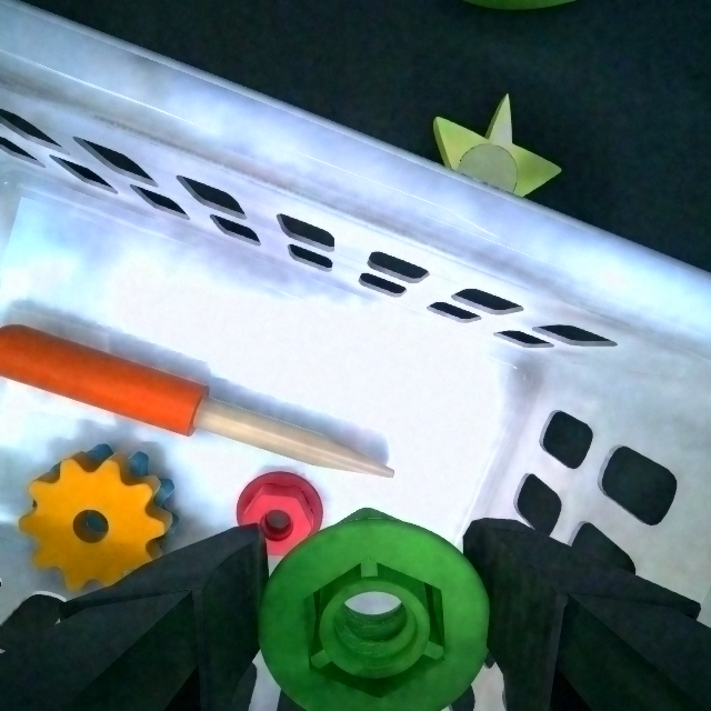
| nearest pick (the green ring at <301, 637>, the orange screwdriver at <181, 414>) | The green ring |
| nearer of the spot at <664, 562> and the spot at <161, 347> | The spot at <664, 562> |
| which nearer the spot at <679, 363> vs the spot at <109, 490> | The spot at <679, 363> |
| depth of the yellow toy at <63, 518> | 20cm |
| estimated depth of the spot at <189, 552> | 7cm |
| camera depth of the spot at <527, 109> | 20cm |
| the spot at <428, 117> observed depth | 20cm |
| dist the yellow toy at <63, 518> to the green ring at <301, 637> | 15cm |
